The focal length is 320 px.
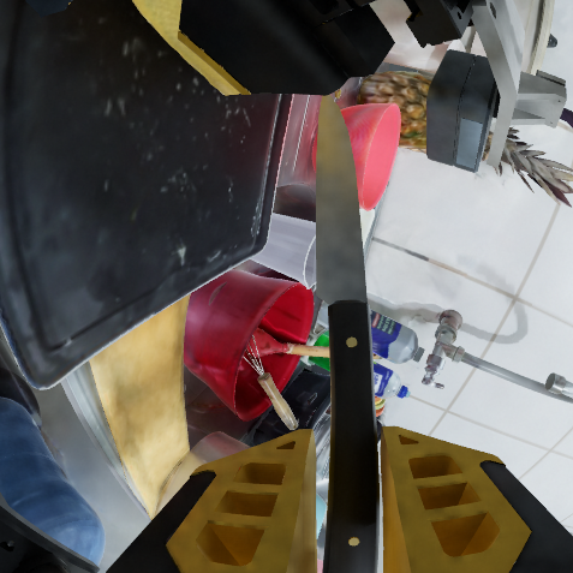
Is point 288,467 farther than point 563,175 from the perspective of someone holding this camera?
No

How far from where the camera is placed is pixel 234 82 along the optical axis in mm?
96

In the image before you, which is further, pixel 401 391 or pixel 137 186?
pixel 401 391

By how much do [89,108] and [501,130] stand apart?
0.16 m

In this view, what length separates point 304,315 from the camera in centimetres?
53.5

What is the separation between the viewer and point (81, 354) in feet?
0.51

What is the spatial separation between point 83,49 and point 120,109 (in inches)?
1.46

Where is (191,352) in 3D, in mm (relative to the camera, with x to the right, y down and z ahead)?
(-129, 86, 411)

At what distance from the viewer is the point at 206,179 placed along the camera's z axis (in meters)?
0.20

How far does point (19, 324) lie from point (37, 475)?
0.60 meters

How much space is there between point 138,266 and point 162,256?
0.02m

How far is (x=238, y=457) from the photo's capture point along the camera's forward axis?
0.07m

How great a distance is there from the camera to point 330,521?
0.07 metres

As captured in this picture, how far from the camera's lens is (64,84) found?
92 millimetres

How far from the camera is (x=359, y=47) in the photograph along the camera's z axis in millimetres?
67

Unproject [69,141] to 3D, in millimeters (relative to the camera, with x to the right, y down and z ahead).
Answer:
(-96, -63, 108)

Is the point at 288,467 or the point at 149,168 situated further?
the point at 149,168

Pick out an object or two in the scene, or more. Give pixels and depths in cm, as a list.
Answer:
- knife [332,227]: 10.8 cm
- wire whisk [288,416]: 49.2 cm
